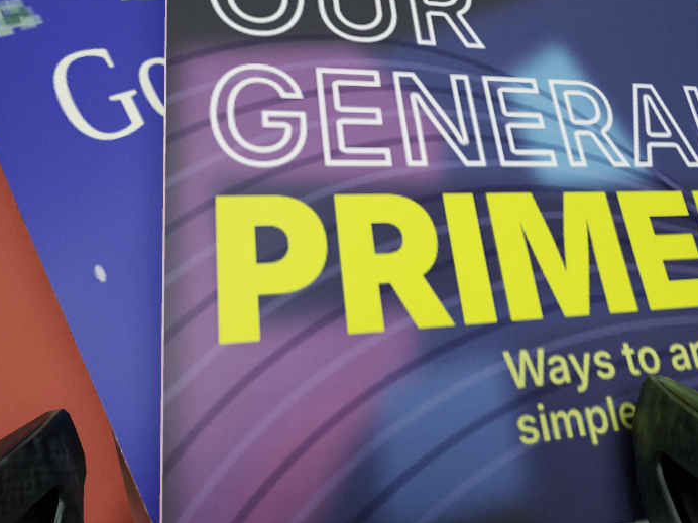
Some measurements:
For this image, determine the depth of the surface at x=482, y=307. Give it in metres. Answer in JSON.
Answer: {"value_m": 0.110}
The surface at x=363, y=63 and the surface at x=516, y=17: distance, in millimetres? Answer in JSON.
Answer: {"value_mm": 44}
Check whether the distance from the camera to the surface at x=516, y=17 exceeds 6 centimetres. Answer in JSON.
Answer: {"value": true}
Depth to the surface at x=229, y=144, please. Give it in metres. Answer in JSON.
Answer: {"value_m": 0.109}
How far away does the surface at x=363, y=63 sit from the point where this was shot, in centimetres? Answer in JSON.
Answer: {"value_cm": 12.3}
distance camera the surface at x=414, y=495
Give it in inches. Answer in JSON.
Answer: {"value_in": 3.7}
